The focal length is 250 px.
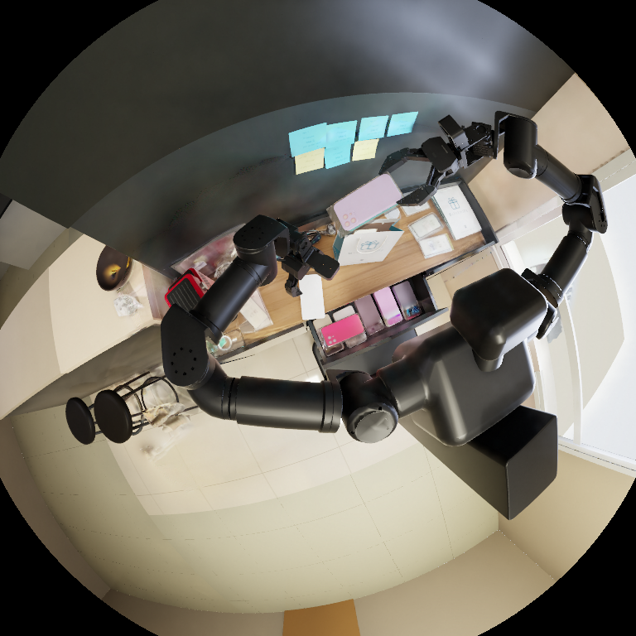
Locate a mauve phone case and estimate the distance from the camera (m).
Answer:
(369, 309), 1.010 m

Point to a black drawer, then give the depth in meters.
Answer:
(417,280), 0.999 meters

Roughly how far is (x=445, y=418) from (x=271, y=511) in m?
1.83

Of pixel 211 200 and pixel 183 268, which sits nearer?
pixel 211 200

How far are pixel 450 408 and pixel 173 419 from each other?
4.264 ft

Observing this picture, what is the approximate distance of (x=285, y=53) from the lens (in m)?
0.22

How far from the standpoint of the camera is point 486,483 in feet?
1.05

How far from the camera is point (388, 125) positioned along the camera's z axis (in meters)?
0.47

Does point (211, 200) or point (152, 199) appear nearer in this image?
point (152, 199)

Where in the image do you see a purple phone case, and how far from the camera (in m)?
(353,209), 0.545 m

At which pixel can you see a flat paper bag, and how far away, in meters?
[460,211], 0.915 meters

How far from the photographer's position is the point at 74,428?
0.77 m

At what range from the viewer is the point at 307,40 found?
0.20 m

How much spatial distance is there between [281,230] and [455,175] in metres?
0.97

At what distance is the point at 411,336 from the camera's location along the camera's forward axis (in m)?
1.29

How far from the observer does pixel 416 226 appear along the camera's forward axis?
0.91 meters

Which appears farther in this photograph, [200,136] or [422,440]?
[422,440]

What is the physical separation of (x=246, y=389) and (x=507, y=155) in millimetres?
651

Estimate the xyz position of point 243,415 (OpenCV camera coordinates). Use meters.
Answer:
(-0.116, 0.150, 0.346)

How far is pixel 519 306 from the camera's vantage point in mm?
257

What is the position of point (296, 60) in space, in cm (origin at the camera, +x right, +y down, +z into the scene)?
(-3.6, -41.8, 24.0)
